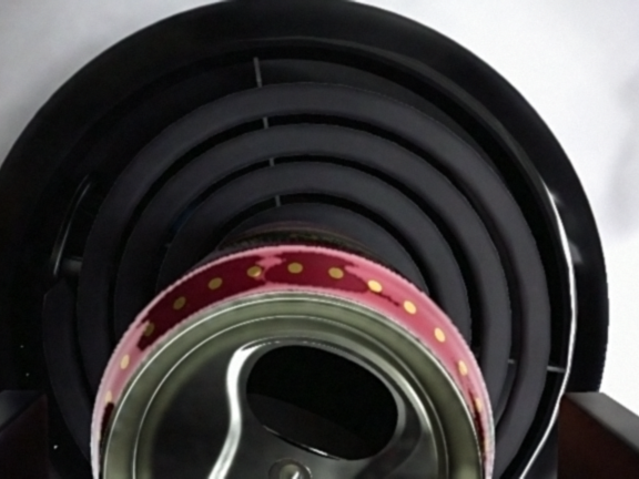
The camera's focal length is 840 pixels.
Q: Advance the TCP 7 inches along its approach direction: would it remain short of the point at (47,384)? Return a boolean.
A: false
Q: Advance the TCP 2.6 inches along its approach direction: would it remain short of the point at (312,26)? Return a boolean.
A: true
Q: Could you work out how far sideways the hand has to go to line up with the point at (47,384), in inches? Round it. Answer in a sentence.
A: The sideways correction needed to align the end effector with the point at (47,384) is 3 inches left.
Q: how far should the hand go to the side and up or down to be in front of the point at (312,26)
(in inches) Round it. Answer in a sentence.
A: To aim the arm at the point at (312,26), jog it 0 inches right and 4 inches up.
